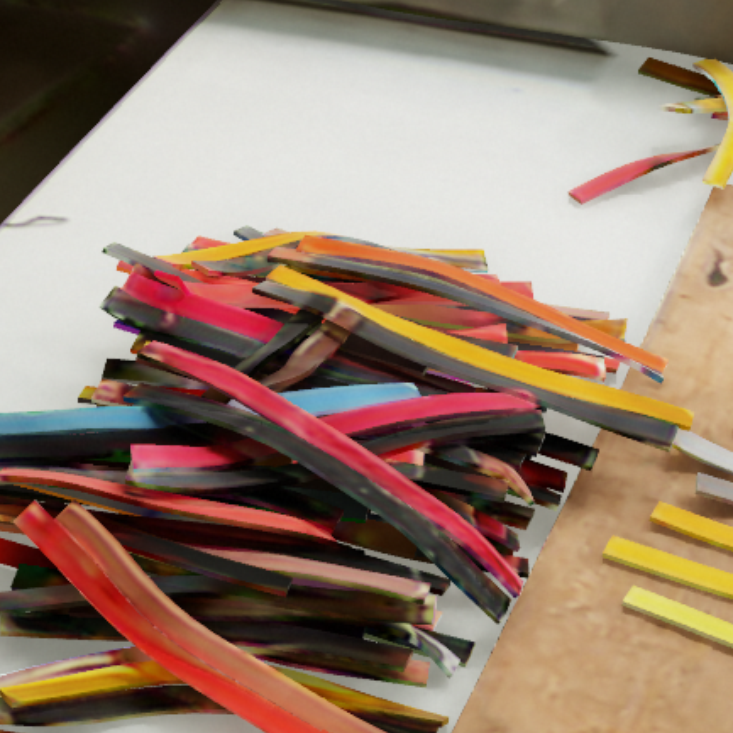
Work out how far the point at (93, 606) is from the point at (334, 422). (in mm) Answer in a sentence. The point at (334, 422) lies at a distance from the point at (93, 606) of about 94mm.
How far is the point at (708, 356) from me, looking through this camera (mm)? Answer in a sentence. Along the camera's viewing axis, the point at (708, 356) is 666mm out.
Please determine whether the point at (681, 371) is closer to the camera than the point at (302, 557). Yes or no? no
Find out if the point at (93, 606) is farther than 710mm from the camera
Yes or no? no
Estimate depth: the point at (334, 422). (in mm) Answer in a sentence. As far as I can tell, the point at (334, 422) is 586mm from the camera.
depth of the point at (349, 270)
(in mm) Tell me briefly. The depth at the point at (349, 270) is 655mm.
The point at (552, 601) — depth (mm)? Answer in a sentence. In this image, the depth of the point at (552, 601) is roughly 572mm.
